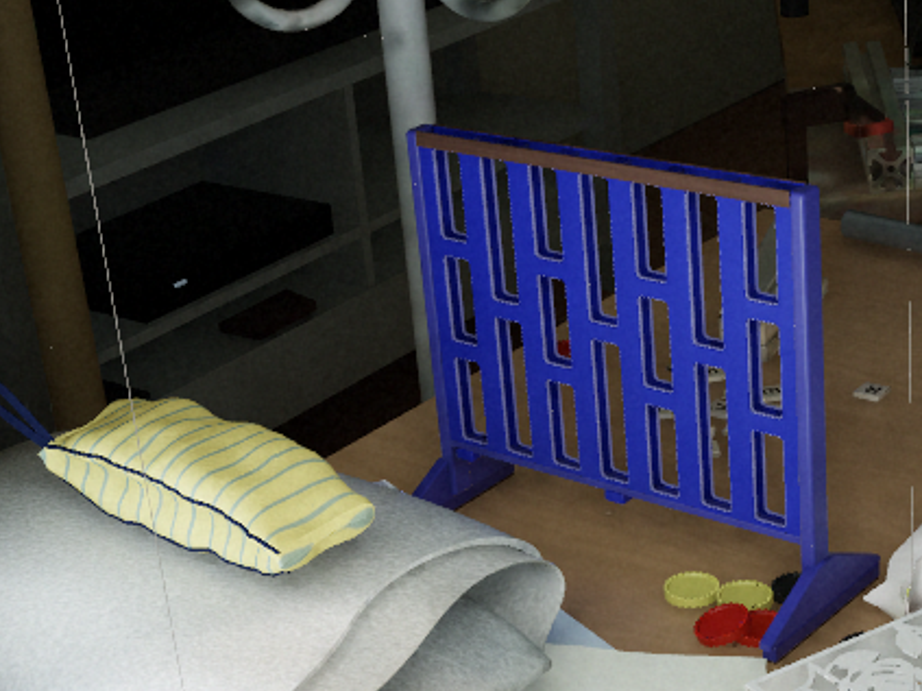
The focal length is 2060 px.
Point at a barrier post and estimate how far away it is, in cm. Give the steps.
Position in the image: (20, 46)
Endpoints: (12, 211), (67, 200)
Apparent size = √((67 - 12)² + (211 - 200)²) = 56 px
Physical size ≈ 6.2 cm
Depth = focal length · physical size / apparent size = 2060 · 6.2 / 56 = 228.1 cm
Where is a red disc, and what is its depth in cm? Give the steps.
Position in the image: (716, 628)
Endpoints: (695, 633), (749, 615)
Apparent size = √((749 - 695)² + (633 - 615)²) = 57 px
Physical size ≈ 3.0 cm
Depth = focal length · physical size / apparent size = 2060 · 3.0 / 57 = 108.4 cm
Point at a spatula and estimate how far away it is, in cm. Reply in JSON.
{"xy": [894, 227], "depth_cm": 158.8}
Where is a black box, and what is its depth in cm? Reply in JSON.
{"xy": [275, 310], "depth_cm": 299.1}
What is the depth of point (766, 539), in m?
1.196
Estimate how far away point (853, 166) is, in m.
1.839
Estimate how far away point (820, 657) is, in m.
1.008
